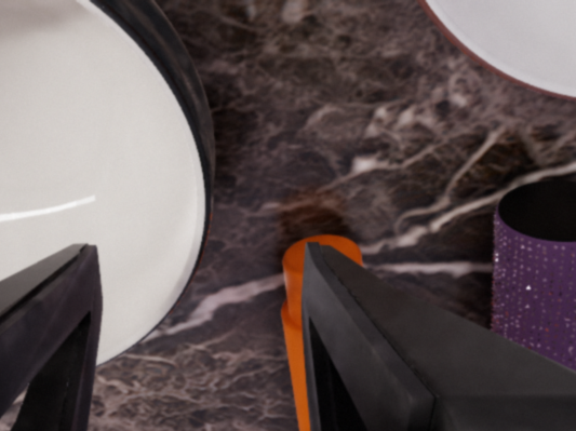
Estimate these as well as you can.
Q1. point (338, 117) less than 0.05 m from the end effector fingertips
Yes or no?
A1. no

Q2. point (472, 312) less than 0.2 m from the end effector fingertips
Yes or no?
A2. yes

